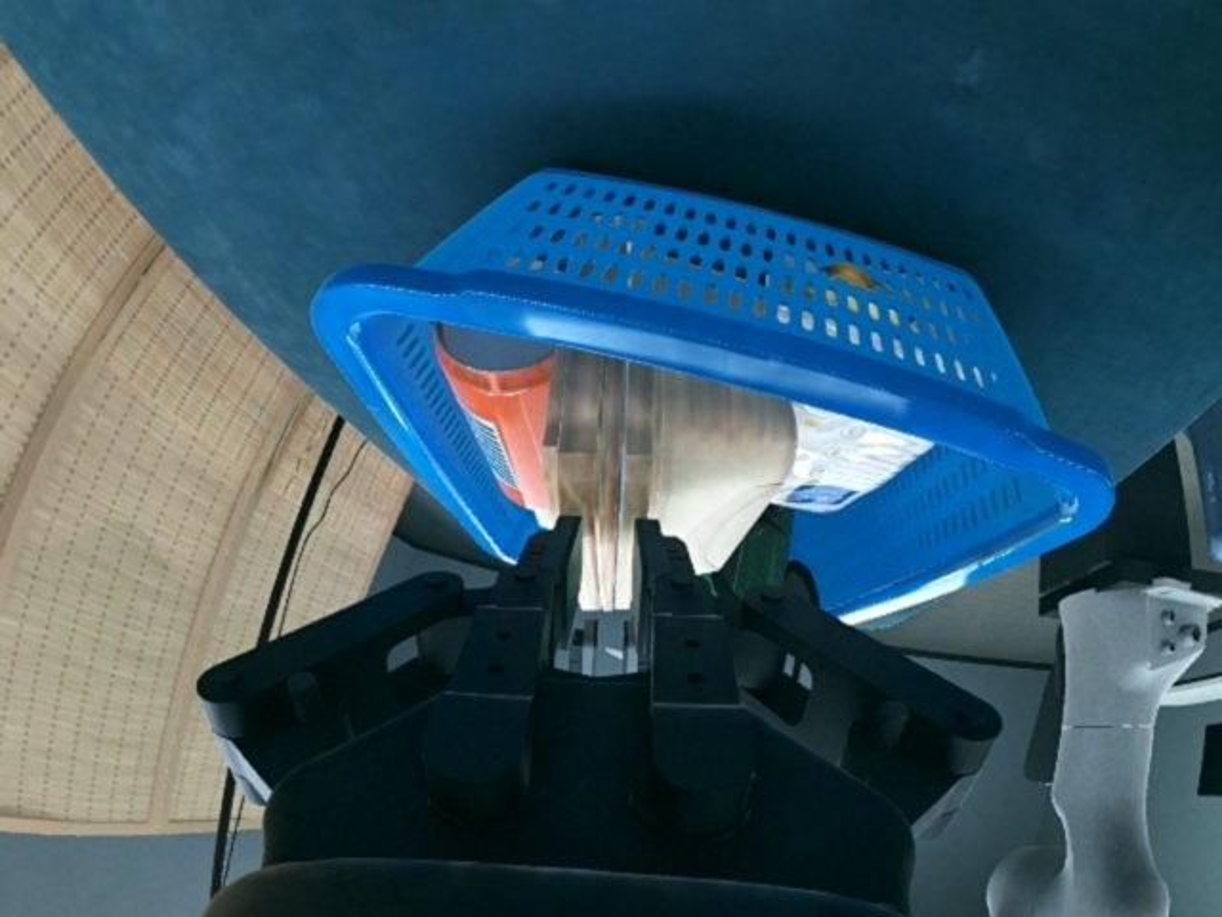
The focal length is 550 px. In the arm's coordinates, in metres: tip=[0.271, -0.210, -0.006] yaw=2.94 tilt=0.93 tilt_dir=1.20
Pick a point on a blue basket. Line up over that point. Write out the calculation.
Blue basket: pixel (709, 232)
Going straight down, the gripper lands at: (620, 509)
Error right in the picture ≈ 0.006 m
Error up in the picture ≈ 0.020 m
Picture right, in the arm's axes = (cos(yaw), sin(yaw)) = (cos(2.94), sin(2.94)) = (-0.980, 0.200)
Picture up, in the arm's axes = (-sin(yaw), cos(yaw)) = (-0.200, -0.980)
Move = error right × picture right + error up × picture up = 0.006 × (-0.980, 0.200) + 0.020 × (-0.200, -0.980) = (-0.010, -0.018) m
Goal = tip + move = (0.271, -0.210) + (-0.010, -0.018) = (0.261, -0.228) m
Length of the move = √((-0.010)² + (-0.018)²) = 0.021 m
Already lined up (within 0.02 m)? 0.021 ≥ 0.02, so no
